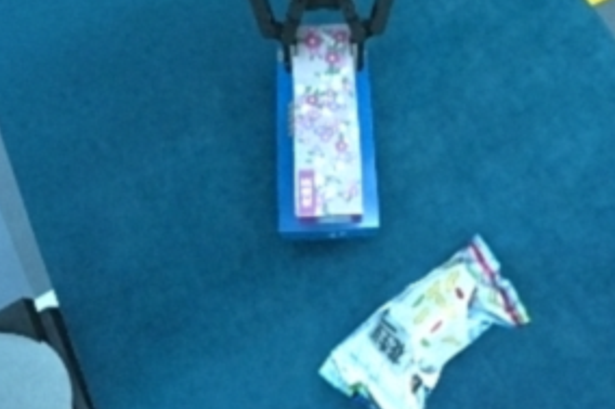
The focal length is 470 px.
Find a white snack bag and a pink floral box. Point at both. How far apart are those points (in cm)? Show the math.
White snack bag: pixel (470, 295), depth ≈ 43.5 cm
Pink floral box: pixel (336, 152), depth ≈ 42.1 cm
Gap across the image ≈ 18.0 cm
Depth gap = 43.5 - 42.1 = 1.4 cm
Total distance = sqrt(gap across the image^2 + depth gap^2) = sqrt(18.0^2 + 1.4^2) = 18.1 cm
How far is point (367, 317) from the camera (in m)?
0.48
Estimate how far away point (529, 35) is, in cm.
58.7
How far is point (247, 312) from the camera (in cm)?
48.0
